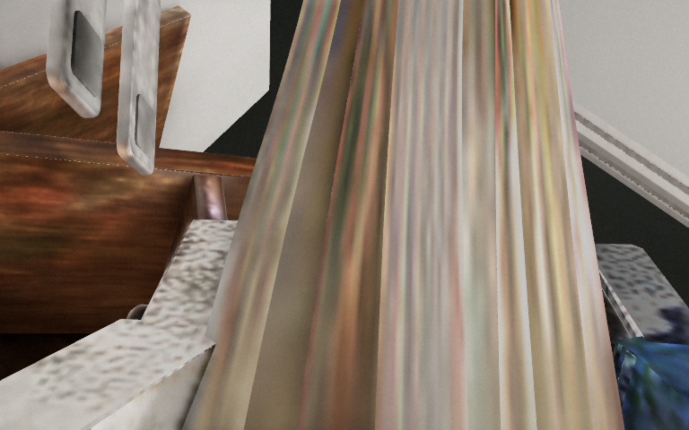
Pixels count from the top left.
**Question:** Is the spot at (119, 305) nearer the camera than the spot at (658, 193) is? Write 1 for yes and 0 for no.
**Answer:** 1

**Question:** Is the spot at (658, 236) nearer the camera than the spot at (100, 176) is? Write 1 for yes and 0 for no.
**Answer:** 0

**Question:** Is the spot at (429, 295) nearer the camera than the spot at (141, 6) is? Write 1 for yes and 0 for no.
**Answer:** 1

**Question:** At what distance from the camera does the spot at (45, 331) appear?
**Answer:** 16 inches

**Question:** Please give distance of the spot at (429, 295) from the spot at (658, 236).
**Answer:** 32 inches

